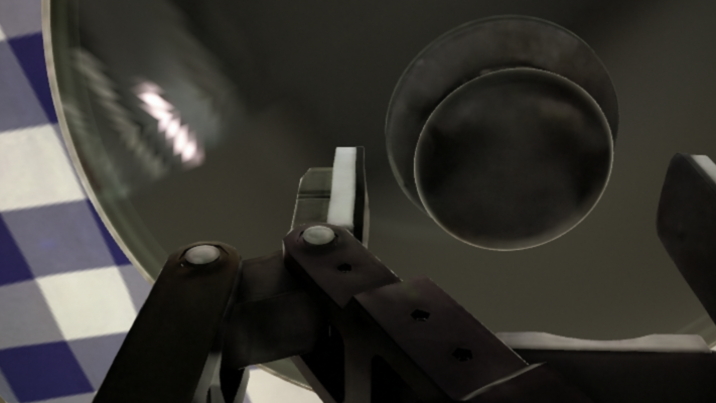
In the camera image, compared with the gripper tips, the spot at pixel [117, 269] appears lower.
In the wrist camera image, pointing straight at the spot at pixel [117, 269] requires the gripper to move down.
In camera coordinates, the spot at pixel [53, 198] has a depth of 34.3 cm.
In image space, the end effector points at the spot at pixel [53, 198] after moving down.
